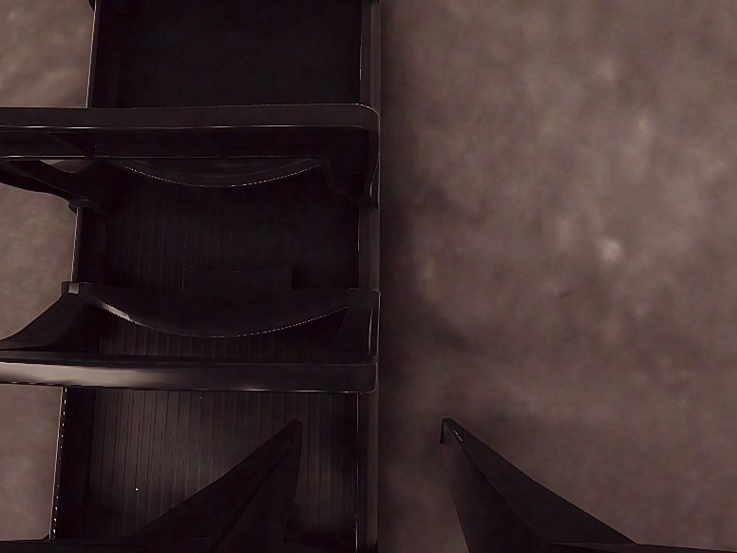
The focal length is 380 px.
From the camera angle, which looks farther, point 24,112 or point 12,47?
point 12,47

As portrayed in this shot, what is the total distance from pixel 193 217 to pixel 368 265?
0.233ft

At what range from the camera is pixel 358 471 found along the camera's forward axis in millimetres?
114

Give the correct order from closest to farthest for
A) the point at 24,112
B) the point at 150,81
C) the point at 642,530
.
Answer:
the point at 24,112
the point at 642,530
the point at 150,81

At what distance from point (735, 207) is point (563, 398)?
102 mm

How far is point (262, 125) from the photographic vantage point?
0.251 ft

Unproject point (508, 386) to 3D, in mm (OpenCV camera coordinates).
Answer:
(53, 42, 141)

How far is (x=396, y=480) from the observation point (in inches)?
5.27

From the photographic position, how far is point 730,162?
15.9 cm

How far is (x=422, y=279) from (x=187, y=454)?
0.353ft

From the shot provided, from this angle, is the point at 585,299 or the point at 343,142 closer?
the point at 343,142

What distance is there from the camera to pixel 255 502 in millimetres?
76

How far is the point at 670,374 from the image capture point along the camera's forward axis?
0.468 ft

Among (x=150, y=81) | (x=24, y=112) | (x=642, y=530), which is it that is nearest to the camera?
(x=24, y=112)

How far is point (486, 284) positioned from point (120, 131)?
0.407 ft

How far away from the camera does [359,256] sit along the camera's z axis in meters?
0.128

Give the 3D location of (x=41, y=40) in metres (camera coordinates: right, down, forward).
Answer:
(-0.142, -0.101, 0.167)

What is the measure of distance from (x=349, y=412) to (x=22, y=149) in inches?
4.54

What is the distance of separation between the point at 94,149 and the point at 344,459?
0.377ft

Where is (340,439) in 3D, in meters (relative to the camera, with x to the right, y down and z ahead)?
(-0.010, 0.058, 0.127)

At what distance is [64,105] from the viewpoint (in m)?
0.161

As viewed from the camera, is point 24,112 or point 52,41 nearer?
point 24,112

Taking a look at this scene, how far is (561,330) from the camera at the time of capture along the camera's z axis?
14.5 centimetres
